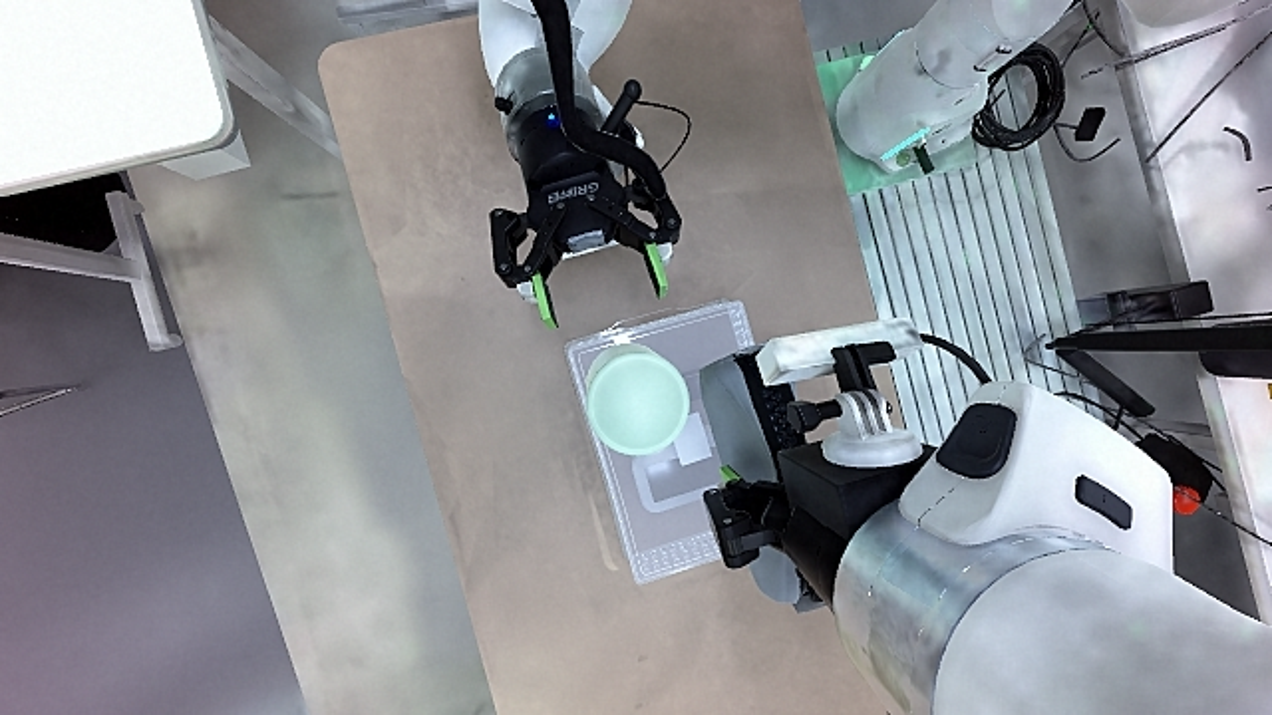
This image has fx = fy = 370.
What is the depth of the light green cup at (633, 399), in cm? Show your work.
Actual span ≈ 6.5 cm
Edges: (586, 399), (689, 399)
Span in the image = 689 - 586 = 103 px
Distance from the camera = focal length * actual span / span in the image = 370 * 6.5 / 103 = 23.3 cm
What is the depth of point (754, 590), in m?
0.48
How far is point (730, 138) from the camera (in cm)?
47.3
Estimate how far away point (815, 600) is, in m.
0.29
